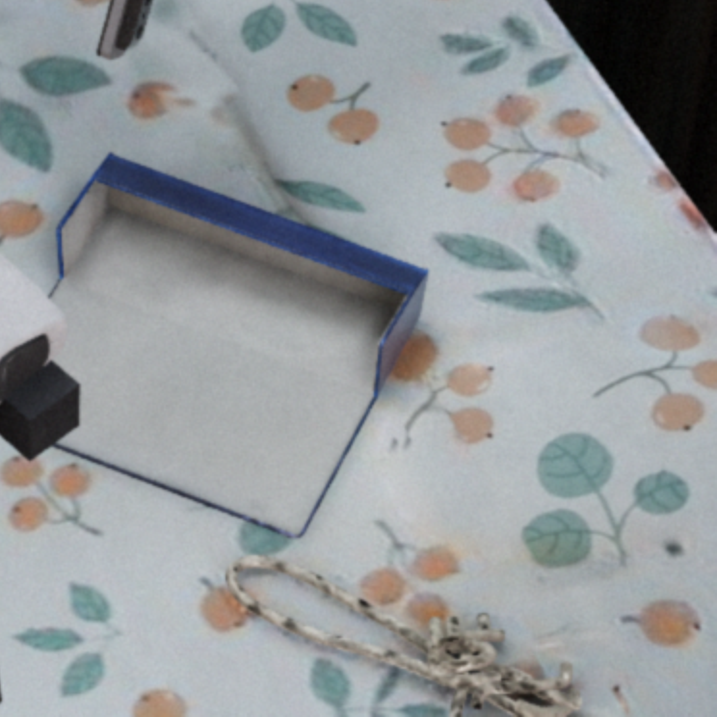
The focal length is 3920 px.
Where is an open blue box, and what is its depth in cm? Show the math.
Location: (243, 382)
Edges: (52, 290), (371, 408)
Apparent size = sqrt((371 - 52)^2 + (408 - 290)^2) = 340 px
Real size ≈ 15.9 cm
Depth = focal length * real size / apparent size = 3920 * 15.9 / 340 = 183.3 cm
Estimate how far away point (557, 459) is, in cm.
174.9
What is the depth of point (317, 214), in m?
1.839
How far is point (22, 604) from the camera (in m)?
1.696
